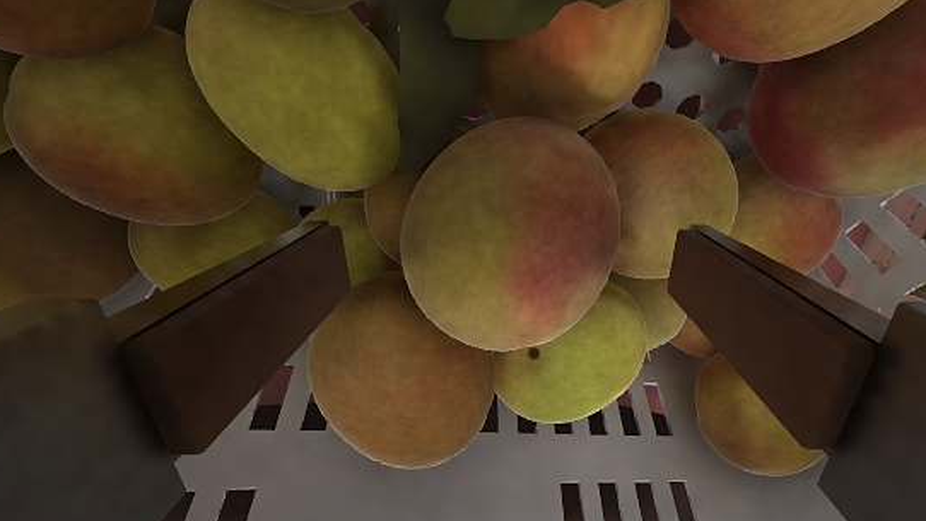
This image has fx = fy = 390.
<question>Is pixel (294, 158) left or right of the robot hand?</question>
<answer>left</answer>
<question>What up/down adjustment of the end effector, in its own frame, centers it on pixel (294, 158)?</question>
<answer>up: 2.0 cm</answer>
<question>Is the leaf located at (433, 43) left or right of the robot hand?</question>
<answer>left</answer>
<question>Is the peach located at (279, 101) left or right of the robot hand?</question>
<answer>left</answer>
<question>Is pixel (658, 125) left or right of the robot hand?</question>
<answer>right</answer>
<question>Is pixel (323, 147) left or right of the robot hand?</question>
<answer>left</answer>
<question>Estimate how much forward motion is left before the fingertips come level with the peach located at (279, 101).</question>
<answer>approx. 1.4 cm</answer>
